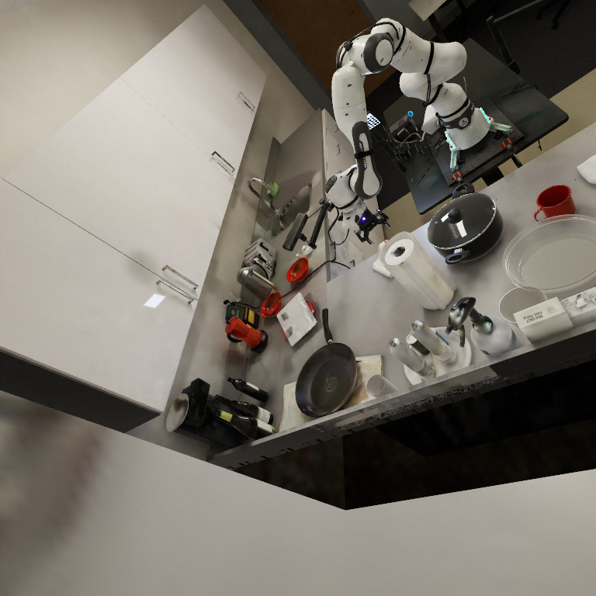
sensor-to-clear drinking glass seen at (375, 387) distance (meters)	1.21
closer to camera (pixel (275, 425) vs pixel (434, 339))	pixel (434, 339)
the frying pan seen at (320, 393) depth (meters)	1.47
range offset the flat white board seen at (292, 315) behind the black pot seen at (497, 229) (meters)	0.66
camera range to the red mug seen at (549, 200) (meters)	1.17
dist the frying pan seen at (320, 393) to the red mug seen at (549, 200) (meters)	1.05
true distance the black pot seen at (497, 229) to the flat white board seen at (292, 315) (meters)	1.02
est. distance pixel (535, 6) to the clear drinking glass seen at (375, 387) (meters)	1.61
